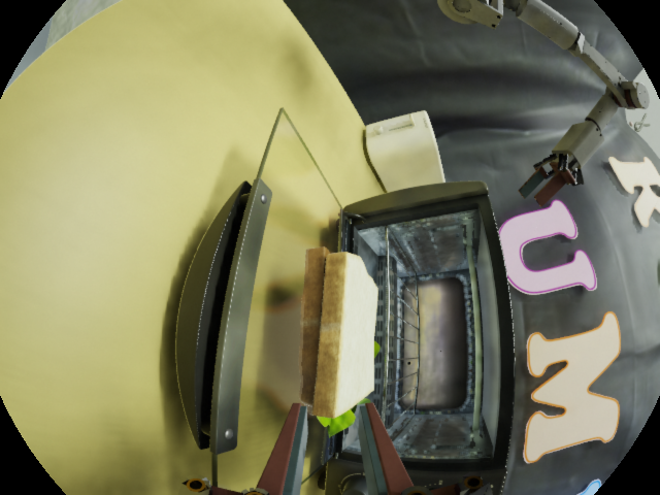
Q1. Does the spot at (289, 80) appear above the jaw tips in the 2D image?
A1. Yes.

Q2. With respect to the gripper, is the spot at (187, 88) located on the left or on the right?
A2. Left.

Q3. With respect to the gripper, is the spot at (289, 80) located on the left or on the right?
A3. Left.

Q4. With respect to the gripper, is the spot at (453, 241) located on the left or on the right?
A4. Right.

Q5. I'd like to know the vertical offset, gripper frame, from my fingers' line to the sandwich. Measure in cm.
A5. Up: 2.8cm.

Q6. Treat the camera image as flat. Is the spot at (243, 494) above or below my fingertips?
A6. Below.

